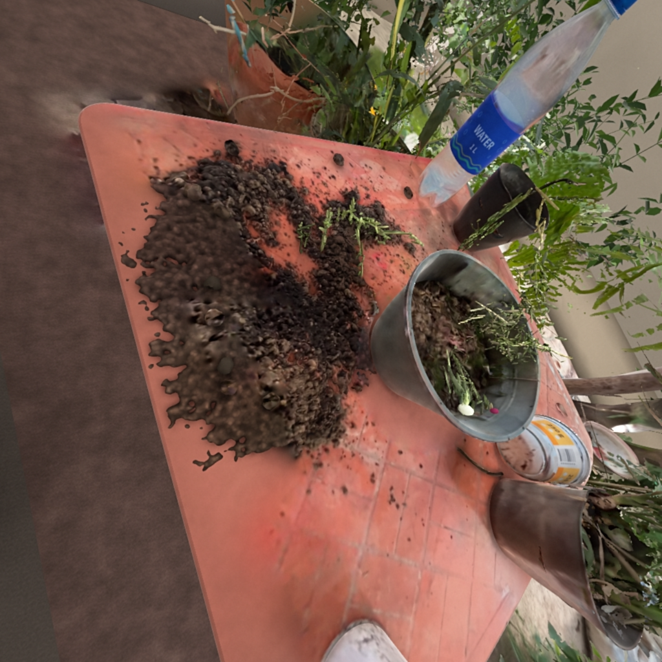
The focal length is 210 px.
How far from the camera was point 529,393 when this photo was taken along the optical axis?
0.26 metres

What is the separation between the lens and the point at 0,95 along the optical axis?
2.647ft

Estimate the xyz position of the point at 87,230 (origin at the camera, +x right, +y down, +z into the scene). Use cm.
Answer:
(-94.4, -39.0, 80.8)

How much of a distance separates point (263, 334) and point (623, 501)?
20.13 inches

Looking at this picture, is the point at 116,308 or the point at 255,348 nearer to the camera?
the point at 255,348

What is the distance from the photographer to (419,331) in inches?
10.63

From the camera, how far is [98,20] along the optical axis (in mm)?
1032

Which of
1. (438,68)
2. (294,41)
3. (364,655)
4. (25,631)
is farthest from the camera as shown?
(294,41)

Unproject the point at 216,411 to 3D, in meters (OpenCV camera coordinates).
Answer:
(-0.120, 0.084, 0.219)

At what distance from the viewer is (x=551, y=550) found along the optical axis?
0.25 meters

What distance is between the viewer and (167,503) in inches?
27.98

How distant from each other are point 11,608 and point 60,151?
1.50m

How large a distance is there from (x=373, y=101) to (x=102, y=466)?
1.68 m

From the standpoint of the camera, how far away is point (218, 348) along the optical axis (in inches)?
9.17

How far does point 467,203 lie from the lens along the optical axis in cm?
45.4

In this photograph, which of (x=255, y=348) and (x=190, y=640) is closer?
(x=255, y=348)

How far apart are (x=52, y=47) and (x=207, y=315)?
5.872 feet

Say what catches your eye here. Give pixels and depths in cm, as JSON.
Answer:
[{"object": "plant pot", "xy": [614, 562], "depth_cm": 28.5}, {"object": "clear plastic bottle", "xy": [512, 97], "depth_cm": 30.4}, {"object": "green plant cutting", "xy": [381, 233], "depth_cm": 35.7}]
